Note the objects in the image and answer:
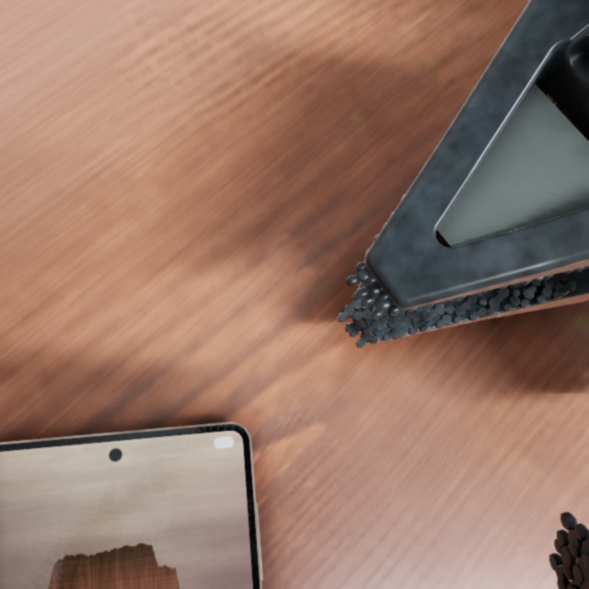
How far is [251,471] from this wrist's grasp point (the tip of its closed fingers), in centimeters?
7.0

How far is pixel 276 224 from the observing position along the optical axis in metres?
0.194

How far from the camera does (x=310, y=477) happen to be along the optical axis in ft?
0.561

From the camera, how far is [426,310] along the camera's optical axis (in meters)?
0.161

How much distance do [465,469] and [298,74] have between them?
156 mm

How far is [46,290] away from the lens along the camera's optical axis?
0.176 metres

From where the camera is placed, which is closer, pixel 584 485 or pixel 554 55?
pixel 554 55

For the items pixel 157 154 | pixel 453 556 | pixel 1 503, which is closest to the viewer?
pixel 1 503

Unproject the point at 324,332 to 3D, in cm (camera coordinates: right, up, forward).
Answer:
(1.0, -1.3, 18.5)

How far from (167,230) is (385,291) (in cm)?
9.4

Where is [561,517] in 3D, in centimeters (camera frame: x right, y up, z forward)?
(4.5, -3.7, 9.2)

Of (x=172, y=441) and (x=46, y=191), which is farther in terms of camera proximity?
(x=46, y=191)

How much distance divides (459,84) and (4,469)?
8.31 inches

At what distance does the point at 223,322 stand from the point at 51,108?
0.099m

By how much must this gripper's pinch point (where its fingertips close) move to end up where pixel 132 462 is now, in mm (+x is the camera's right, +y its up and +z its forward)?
(-42, -7, 65)

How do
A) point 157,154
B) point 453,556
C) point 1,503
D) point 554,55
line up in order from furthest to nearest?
1. point 157,154
2. point 453,556
3. point 1,503
4. point 554,55

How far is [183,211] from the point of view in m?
0.191

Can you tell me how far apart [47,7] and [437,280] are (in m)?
0.185

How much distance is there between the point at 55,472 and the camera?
0.153 metres

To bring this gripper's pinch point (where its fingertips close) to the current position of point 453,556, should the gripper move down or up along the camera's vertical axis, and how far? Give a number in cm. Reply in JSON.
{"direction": "down", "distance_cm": 4.0}

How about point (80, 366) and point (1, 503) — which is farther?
point (80, 366)

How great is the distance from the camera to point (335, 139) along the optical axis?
208 millimetres

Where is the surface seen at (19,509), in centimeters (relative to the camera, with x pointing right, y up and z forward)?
(-7.4, -5.8, 14.9)

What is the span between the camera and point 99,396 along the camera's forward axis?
0.169 meters

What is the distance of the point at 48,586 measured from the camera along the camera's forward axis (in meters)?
0.145

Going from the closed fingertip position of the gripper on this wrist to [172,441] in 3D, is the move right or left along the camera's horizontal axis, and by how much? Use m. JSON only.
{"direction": "left", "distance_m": 0.032}

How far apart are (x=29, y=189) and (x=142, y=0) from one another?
0.291 ft
